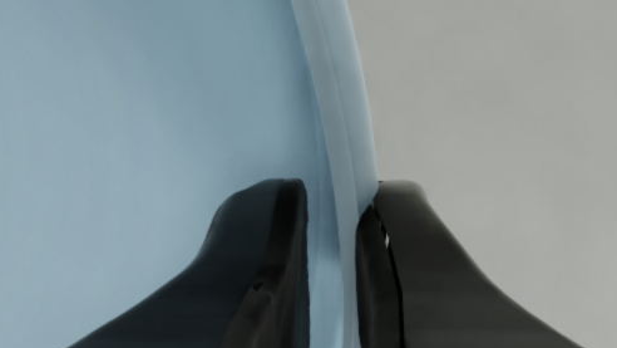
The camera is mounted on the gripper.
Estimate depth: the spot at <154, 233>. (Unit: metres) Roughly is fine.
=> Depth: 0.15 metres.
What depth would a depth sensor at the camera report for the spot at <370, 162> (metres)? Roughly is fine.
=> Its depth is about 0.11 metres.
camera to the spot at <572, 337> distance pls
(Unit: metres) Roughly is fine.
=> It's 0.23 metres away.
